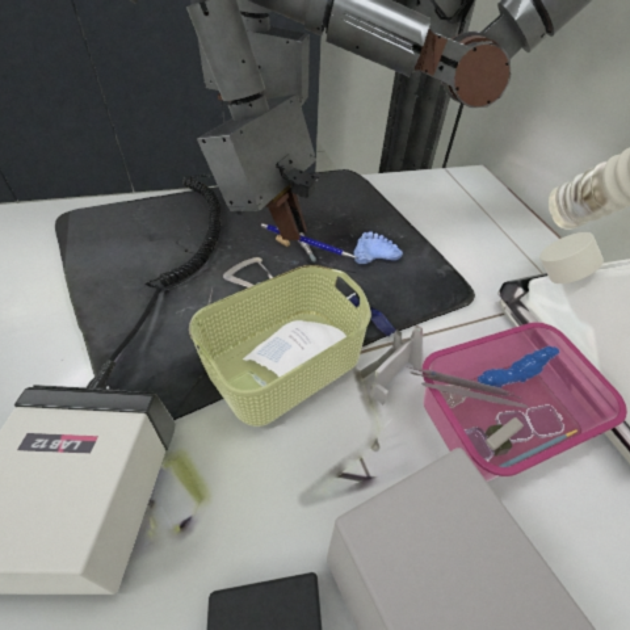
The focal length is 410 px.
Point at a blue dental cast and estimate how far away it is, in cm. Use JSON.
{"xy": [374, 247], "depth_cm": 64.0}
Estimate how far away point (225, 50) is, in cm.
40.2
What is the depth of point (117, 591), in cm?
30.9
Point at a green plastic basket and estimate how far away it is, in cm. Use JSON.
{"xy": [261, 398], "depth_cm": 37.2}
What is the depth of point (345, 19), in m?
0.41
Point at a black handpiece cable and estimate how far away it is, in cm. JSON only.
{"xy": [214, 219], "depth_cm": 61.8}
